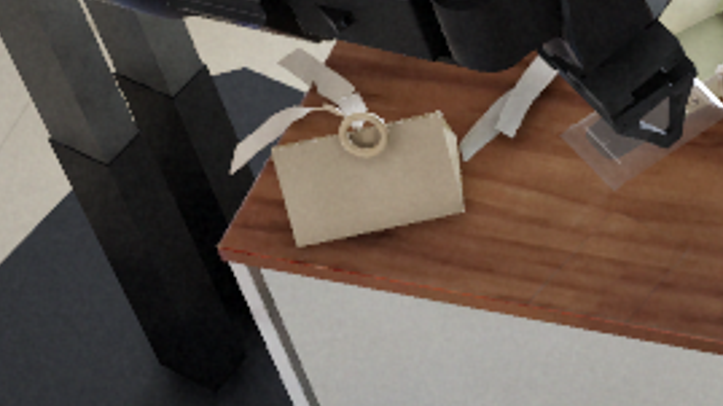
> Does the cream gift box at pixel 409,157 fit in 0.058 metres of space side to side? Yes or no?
no
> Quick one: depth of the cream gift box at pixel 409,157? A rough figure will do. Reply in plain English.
Approximately 1.9 metres.
